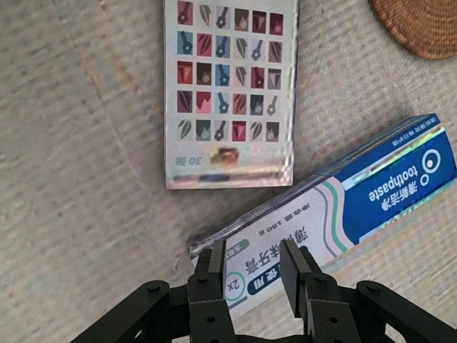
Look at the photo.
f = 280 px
- fingertips → the white box near (206, 101): 11.4 cm
- fingertip move to the spot at (157, 40) (L/R, U/D, F/B): 6.6 cm left; 13.2 cm up; 7.9 cm forward
- forward fingertip travel left to the spot at (1, 319): 4.1 cm
- Own-frame vertical gripper shift toward the spot at (1, 319): down
- lateral correction for the spot at (1, 319): left
